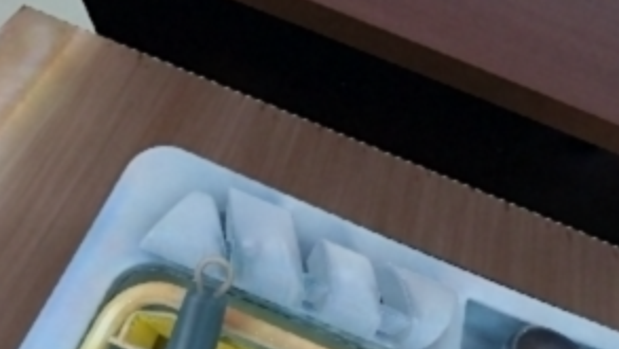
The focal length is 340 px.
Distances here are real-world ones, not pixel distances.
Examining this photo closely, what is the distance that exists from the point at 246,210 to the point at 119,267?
0.180ft

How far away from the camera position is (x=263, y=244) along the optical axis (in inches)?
4.67

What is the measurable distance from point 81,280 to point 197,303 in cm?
5.6

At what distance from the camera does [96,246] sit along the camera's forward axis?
0.379 ft

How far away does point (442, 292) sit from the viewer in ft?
0.44

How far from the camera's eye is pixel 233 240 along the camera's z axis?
0.12m

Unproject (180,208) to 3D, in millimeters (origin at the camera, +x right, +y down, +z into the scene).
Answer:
(-49, 14, 115)

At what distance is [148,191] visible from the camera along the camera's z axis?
0.435 feet

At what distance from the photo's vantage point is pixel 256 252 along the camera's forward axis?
0.12 metres

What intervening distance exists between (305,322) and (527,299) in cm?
10.4

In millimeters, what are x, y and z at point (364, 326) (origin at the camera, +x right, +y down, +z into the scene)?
(19, 61, 127)

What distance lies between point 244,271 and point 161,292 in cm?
3.3

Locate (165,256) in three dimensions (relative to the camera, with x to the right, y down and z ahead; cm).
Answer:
(-5.9, 3.5, 12.1)

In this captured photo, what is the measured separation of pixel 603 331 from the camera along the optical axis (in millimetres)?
171

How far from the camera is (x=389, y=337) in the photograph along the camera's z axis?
13.6cm

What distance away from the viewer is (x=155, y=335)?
0.443 ft

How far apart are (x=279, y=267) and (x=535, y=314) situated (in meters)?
0.12

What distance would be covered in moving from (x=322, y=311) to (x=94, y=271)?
0.09 meters
